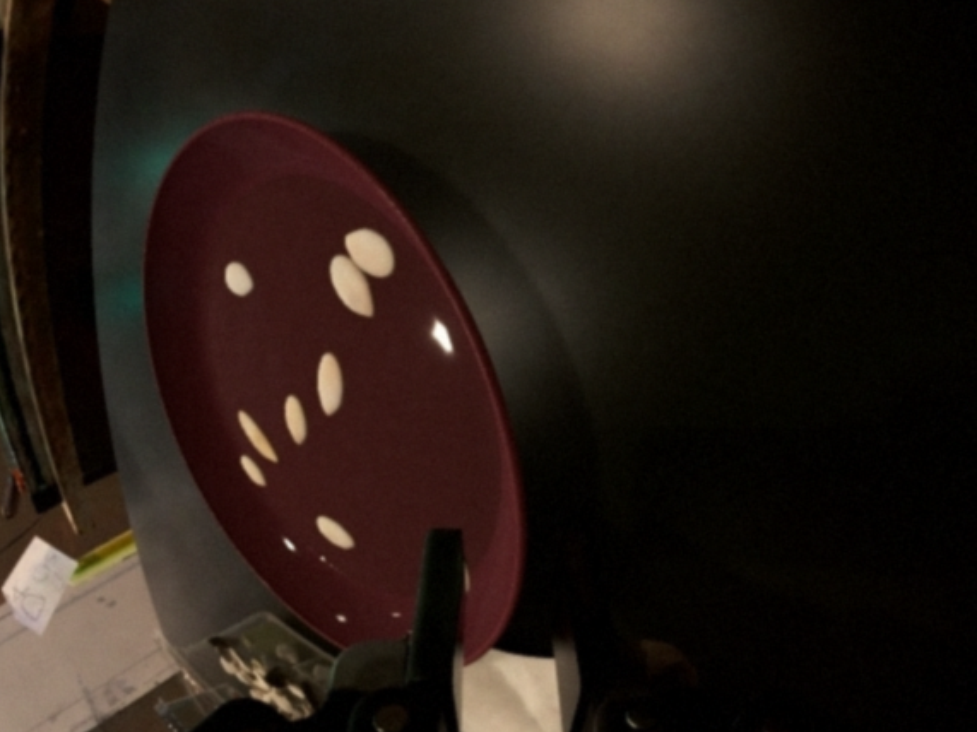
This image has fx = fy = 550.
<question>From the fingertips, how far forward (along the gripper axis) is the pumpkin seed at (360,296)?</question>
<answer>2.0 in</answer>
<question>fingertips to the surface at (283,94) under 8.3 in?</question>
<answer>Yes</answer>
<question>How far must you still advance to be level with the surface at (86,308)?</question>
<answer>10.8 in</answer>
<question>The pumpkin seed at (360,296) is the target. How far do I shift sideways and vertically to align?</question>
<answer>1.4 in to the left, 1.6 in up</answer>
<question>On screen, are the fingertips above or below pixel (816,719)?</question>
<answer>Above</answer>
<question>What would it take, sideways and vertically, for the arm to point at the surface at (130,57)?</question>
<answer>6.8 in to the left, 5.5 in up</answer>
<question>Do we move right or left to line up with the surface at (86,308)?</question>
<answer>Left</answer>
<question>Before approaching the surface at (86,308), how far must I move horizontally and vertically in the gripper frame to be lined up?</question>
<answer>13.2 in to the left, 0.7 in down</answer>
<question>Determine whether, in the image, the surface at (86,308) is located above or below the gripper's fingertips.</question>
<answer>Above</answer>
